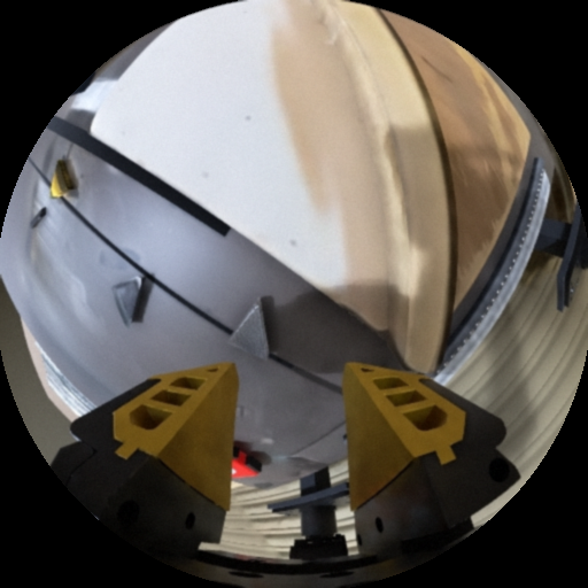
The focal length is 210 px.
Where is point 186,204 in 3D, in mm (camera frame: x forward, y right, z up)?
(90, -56, 46)

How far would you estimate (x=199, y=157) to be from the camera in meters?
0.069

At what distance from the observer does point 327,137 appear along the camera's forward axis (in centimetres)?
6.8

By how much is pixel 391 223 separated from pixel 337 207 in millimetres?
23

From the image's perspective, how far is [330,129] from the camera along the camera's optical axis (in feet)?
0.217

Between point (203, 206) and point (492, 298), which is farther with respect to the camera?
point (492, 298)

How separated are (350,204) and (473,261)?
8.3 centimetres

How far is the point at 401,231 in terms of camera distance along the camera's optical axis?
68mm

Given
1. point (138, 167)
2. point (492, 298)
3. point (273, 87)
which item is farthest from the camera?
point (492, 298)

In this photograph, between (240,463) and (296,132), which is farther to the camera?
(240,463)

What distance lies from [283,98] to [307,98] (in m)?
0.010

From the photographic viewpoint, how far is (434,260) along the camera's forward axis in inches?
2.65

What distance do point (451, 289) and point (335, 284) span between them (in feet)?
0.177

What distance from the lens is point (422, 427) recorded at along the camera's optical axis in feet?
0.139

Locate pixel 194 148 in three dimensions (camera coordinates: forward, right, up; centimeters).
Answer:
(6.7, -4.3, 6.3)

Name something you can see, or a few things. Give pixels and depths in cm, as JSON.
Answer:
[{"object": "silver metal moulding strip", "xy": [497, 289], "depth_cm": 9.7}, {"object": "triangular offcut", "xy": [249, 338], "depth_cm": 10.6}]

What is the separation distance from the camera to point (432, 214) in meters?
0.061

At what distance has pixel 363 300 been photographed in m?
0.093
